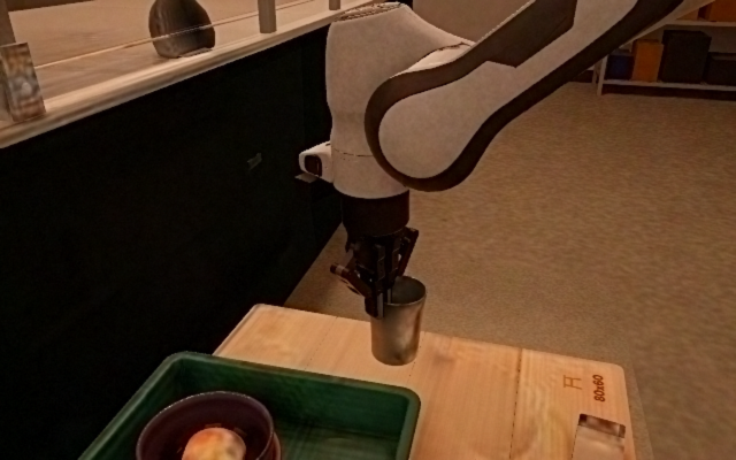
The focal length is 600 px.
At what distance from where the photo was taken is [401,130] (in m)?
0.451

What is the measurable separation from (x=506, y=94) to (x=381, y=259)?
0.914 feet

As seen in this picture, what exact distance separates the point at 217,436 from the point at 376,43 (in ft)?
1.399

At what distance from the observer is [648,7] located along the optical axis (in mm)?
384

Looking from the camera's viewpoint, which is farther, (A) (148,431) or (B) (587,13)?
(A) (148,431)

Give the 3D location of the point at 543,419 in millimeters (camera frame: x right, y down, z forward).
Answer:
(231, 249, 784)

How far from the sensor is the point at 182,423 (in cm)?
69.6

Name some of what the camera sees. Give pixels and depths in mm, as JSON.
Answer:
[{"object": "grey cup", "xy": [409, 307], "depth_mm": 704}]

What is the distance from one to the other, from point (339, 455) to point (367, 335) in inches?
9.96

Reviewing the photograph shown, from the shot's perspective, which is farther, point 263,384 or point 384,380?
point 384,380

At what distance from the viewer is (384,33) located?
1.727 feet

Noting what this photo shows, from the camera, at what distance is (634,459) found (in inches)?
28.51

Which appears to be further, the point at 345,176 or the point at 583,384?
the point at 583,384

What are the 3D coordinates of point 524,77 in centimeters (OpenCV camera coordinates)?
(11.0, -10.7, 41.9)

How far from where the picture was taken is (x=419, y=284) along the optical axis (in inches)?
29.61

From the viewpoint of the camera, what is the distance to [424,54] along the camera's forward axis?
1.756ft

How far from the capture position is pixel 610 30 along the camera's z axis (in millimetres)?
394

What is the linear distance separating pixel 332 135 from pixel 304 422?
1.267ft
